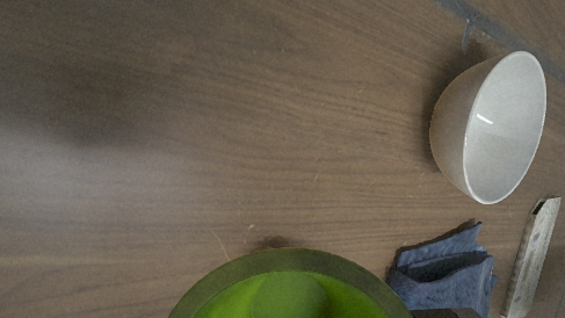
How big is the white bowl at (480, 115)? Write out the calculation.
Physical size ≈ 13.7 cm
Edges: (451, 182), (534, 57)
Apparent size = √((534 - 451)² + (182 - 57)²) = 150 px
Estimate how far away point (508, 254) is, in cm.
55.1
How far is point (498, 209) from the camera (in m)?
0.495
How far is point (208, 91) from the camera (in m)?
0.227
